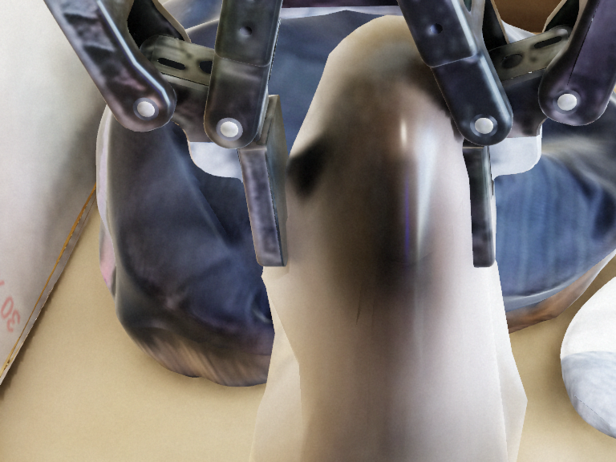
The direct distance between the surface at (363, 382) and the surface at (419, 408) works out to 1.4 cm.
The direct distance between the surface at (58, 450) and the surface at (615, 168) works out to 26.7 cm.
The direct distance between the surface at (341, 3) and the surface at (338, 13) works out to 35.0 cm.
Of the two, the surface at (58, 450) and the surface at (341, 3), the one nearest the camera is the surface at (341, 3).
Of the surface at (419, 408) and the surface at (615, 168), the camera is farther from the surface at (615, 168).
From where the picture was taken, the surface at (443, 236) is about 37.9 cm away.
